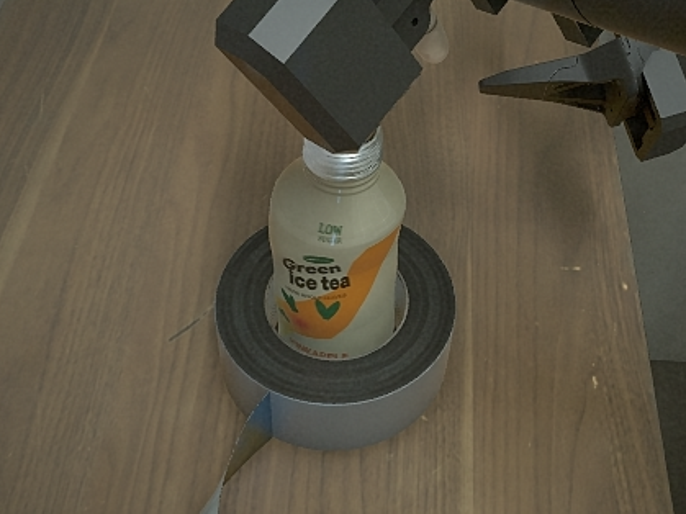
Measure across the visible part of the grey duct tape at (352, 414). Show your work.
True span ~ 12.0 cm
Edges: (221, 363), (443, 378)
Span in the image = sqrt((443 - 221)**2 + (378 - 363)**2) = 223 px
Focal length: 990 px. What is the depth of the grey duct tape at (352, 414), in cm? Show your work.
Distance = focal length * true span / span in the image = 990 * 12.0 / 223 = 53.3 cm
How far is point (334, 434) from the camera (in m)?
0.52
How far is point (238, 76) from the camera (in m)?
0.74
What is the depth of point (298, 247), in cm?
47.0
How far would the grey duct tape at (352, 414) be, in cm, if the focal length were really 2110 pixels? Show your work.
Distance = focal length * true span / span in the image = 2110 * 12.0 / 223 = 113.5 cm
